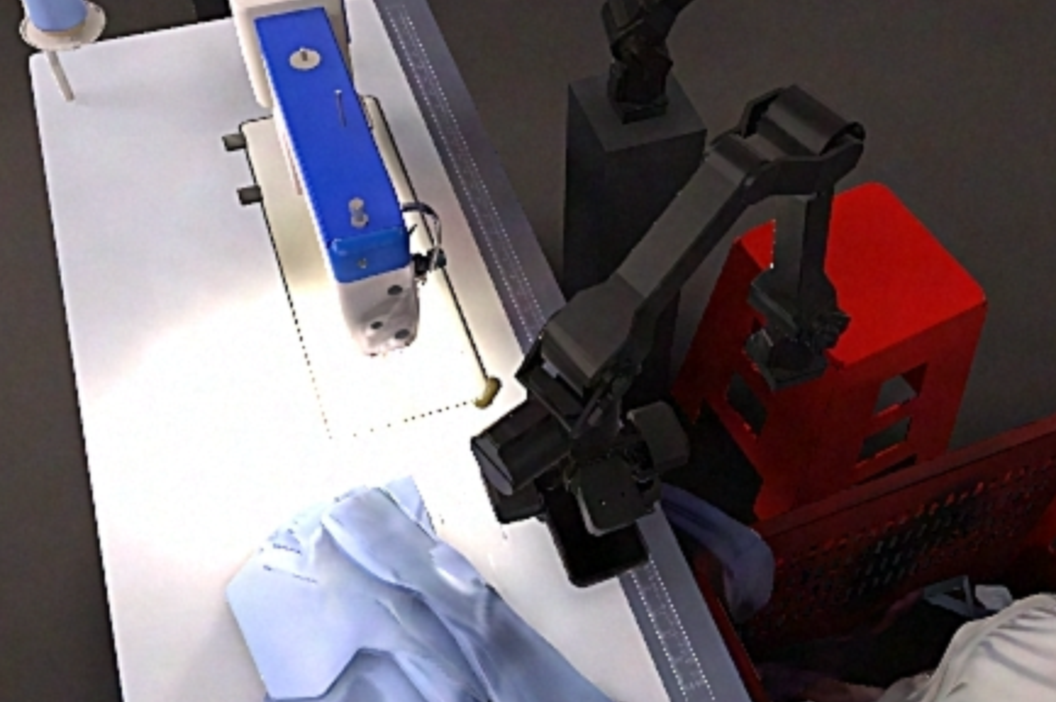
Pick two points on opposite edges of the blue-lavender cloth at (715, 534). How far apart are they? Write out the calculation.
Real size ≈ 16.6 cm
Endpoints: (683, 490), (765, 603)
Apparent size = √((765 − 683)² + (603 − 490)²) = 140 px
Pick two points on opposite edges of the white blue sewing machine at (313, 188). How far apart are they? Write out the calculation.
Real size ≈ 17.5 cm
Endpoints: (263, 208), (399, 156)
Apparent size = √((399 − 263)² + (208 − 156)²) = 146 px
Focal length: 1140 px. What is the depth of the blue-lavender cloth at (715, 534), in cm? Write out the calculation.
Distance = focal length × real size / apparent size = 1140 × 16.6 / 140 = 135.2 cm
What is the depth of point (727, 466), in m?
2.047
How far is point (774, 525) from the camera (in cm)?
133.0
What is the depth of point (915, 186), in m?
2.502
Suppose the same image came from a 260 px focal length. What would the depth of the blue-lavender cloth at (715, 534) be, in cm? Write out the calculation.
Distance = focal length × real size / apparent size = 260 × 16.6 / 140 = 30.8 cm
